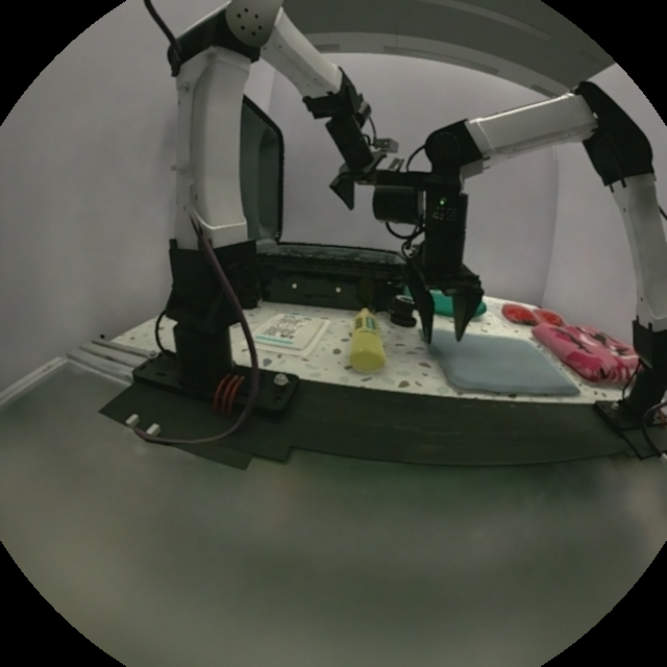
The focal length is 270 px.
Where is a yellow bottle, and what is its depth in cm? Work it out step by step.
Pixel: (362, 351)
Opposite edges: (351, 341), (381, 341)
Size in the image = 381 − 351 = 30 px
Physical size ≈ 4.0 cm
Distance from the camera = focal length × physical size ÷ size in the image = 270 × 4.0 ÷ 30 = 36.0 cm
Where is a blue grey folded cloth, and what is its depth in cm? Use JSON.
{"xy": [485, 359], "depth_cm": 37.7}
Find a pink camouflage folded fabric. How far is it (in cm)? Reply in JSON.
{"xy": [606, 354], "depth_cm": 32.5}
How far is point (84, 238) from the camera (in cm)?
29.3
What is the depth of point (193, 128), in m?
0.161
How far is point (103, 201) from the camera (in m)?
0.309
